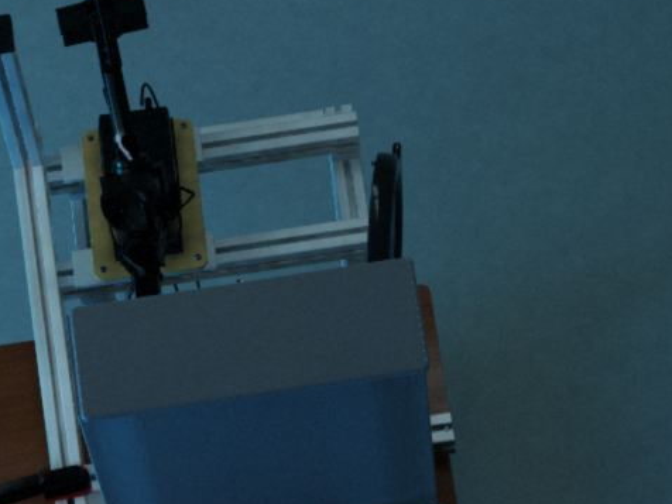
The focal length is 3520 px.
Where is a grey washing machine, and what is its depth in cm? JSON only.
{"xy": [256, 400], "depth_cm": 385.2}
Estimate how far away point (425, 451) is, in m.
4.01
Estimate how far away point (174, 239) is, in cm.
420.5
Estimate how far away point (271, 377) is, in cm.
384.2
